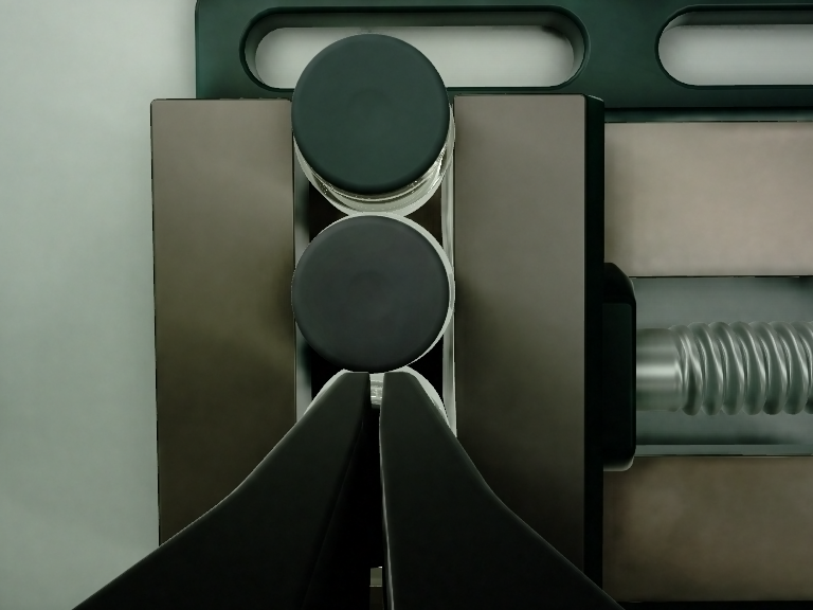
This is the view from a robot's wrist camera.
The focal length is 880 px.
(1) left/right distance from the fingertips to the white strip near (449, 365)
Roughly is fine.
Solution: right by 1 centimetre
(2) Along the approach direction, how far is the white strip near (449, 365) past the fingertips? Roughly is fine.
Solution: 2 centimetres
